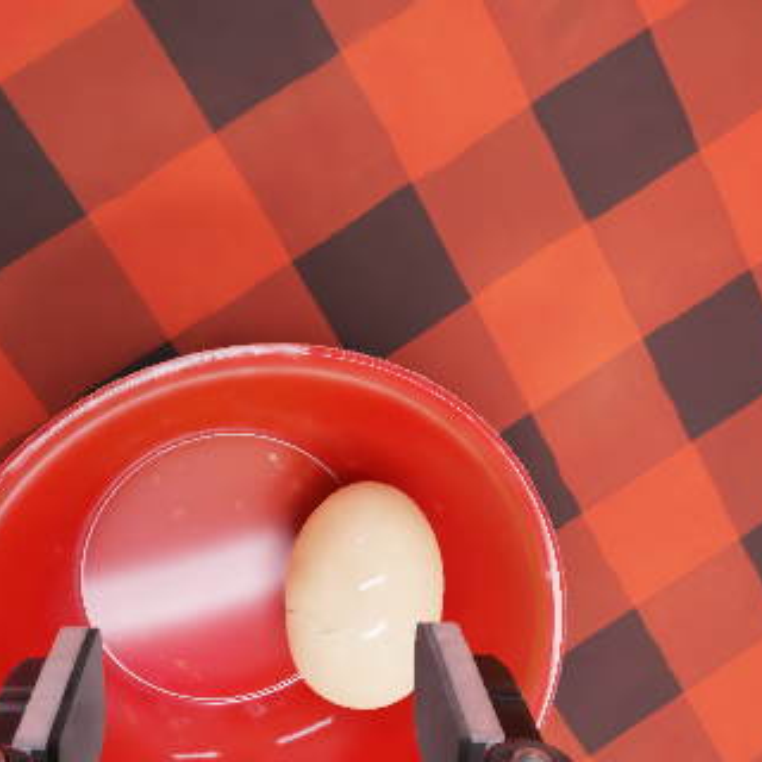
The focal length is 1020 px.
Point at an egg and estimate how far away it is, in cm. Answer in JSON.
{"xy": [365, 565], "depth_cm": 26.9}
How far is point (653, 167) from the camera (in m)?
0.30
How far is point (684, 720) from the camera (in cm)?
35.5
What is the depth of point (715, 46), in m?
0.30
